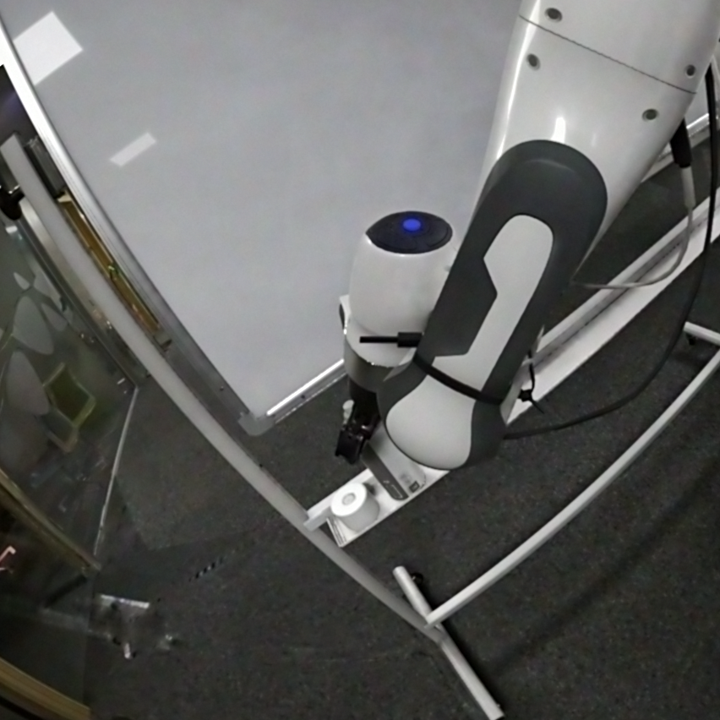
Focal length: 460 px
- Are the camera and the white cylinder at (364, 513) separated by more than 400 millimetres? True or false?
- true
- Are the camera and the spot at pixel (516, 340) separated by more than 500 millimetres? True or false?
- false
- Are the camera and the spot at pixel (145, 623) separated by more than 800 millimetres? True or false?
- true
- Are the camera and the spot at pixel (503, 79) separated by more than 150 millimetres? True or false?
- true
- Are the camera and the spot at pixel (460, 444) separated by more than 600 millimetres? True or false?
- false
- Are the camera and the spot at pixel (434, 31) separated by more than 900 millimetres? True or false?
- false
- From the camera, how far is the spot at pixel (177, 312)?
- 535 millimetres
